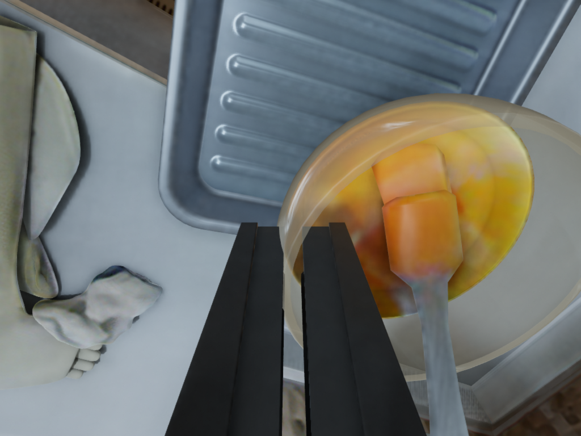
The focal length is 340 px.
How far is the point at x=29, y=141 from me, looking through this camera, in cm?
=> 28.0
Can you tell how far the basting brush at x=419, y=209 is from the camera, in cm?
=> 10.3
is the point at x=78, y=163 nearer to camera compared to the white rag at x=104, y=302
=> yes
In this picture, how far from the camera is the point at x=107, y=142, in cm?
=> 30.3
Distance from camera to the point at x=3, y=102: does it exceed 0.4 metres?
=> no
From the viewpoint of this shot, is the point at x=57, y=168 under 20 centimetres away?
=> no
